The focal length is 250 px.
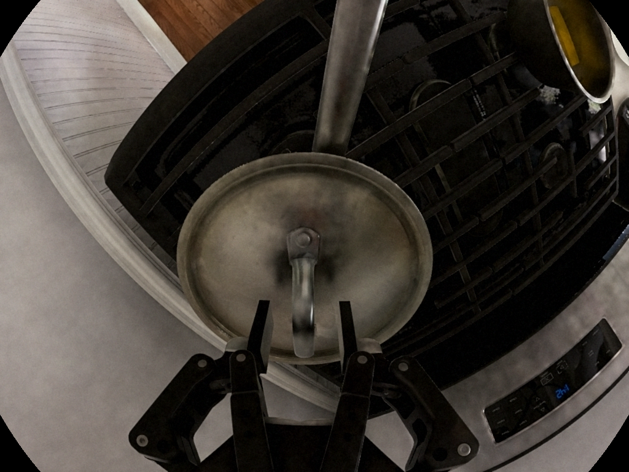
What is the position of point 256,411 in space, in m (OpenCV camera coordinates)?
(-0.021, 0.064, 0.074)

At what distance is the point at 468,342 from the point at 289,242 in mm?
407

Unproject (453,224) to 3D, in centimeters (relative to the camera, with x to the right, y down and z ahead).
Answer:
(20.6, -1.7, 33.0)

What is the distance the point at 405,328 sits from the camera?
0.429m

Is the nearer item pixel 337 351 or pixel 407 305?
pixel 407 305

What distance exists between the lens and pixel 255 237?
0.501ft

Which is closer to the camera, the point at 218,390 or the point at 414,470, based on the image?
the point at 414,470

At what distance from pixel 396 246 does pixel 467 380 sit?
31.7cm

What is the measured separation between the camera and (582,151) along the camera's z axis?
253 millimetres

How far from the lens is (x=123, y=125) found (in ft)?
1.346

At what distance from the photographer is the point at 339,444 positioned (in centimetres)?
6.3

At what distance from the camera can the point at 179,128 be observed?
0.793 feet

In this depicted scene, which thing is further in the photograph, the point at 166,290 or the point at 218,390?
the point at 166,290

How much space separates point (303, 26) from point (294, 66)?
0.067 m

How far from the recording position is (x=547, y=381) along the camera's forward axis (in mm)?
204

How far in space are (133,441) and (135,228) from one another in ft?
1.274

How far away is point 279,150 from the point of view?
0.857ft
